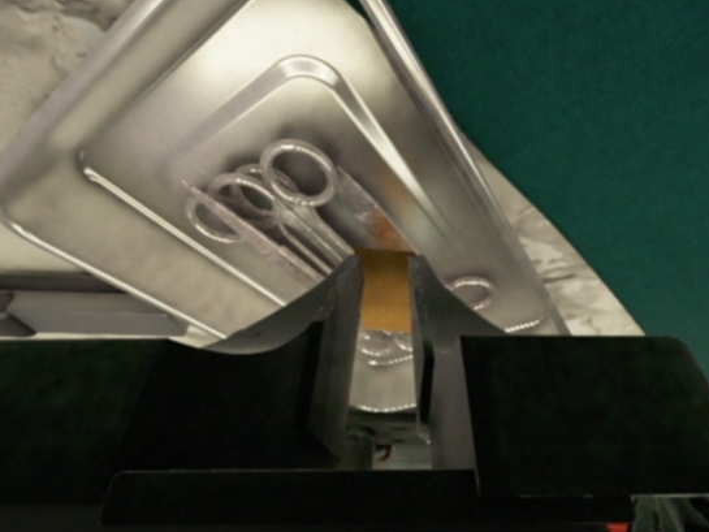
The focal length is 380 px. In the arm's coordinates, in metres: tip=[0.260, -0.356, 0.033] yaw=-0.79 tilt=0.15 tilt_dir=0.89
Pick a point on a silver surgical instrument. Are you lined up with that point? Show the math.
Silver surgical instrument: at (293, 213)
Where the gripper would land: (387, 206)
Gap right in the picture ≈ -0.037 m
Gap up in the picture ≈ 0.005 m
Picture right, in the arm's axes = (cos(yaw), sin(yaw)) = (cos(-0.79), sin(-0.79)) = (0.704, -0.710)
Picture up, in the arm's axes = (-sin(yaw), cos(yaw)) = (0.710, 0.704)
Move = gap right × picture right + gap up × picture up = -0.037 × (0.704, -0.710) + 0.005 × (0.710, 0.704) = (-0.022, 0.030) m
Goal = tip + move = (0.260, -0.356) + (-0.022, 0.030) = (0.238, -0.326) m
Distance to move = √((-0.022)² + 0.030²) = 0.037 m
Lined up (within 0.02 m)? 0.037 ≥ 0.02, so no
